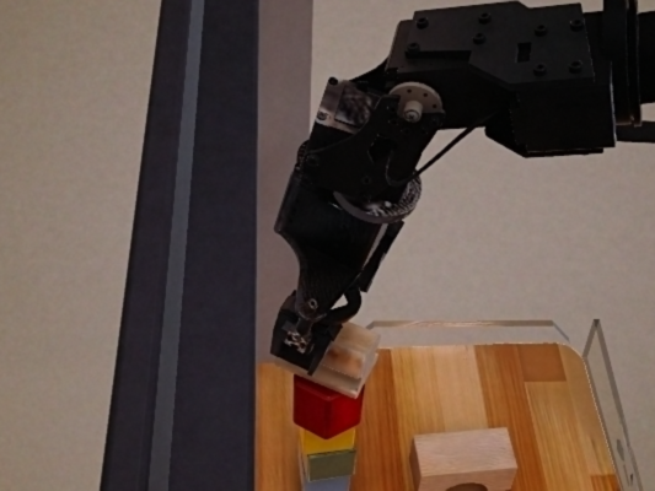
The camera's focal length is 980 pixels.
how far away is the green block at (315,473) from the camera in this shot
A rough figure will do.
about 58 cm
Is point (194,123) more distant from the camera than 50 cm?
no
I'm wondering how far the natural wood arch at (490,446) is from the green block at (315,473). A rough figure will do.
about 11 cm
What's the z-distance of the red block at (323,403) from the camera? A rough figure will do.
about 52 cm
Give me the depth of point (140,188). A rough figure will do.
about 24 cm
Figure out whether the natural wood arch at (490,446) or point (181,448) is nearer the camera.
point (181,448)
